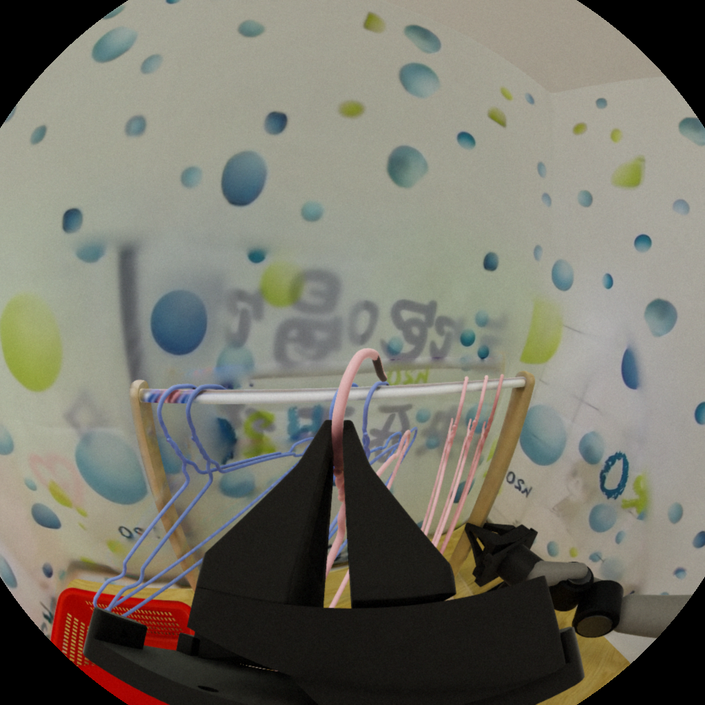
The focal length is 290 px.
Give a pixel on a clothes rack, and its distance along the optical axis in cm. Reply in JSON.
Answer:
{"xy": [515, 414], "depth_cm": 32.1}

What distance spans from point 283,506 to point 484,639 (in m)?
0.053

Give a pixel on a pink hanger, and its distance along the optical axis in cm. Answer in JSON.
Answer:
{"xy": [339, 418], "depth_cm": 10.0}

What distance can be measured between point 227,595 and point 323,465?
0.160 feet

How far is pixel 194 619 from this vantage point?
3.0cm

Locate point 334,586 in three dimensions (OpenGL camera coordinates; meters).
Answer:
(-0.035, -0.450, -0.426)

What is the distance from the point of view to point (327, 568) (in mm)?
121

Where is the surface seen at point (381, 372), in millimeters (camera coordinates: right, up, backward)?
(15, -10, -142)

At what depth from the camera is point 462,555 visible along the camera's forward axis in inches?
14.89

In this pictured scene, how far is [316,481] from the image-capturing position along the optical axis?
71 millimetres

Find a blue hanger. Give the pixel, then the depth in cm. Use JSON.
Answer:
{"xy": [186, 461], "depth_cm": 22.9}

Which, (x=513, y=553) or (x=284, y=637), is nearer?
(x=284, y=637)

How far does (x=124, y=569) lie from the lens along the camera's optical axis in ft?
0.550

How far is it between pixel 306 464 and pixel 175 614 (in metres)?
0.477

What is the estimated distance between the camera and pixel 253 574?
4.0 cm

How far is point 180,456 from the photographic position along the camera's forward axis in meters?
0.224

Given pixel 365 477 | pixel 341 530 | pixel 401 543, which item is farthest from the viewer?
pixel 341 530

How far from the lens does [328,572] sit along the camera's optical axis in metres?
0.120

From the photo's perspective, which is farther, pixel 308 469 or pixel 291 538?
pixel 308 469

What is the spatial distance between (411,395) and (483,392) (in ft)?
0.271
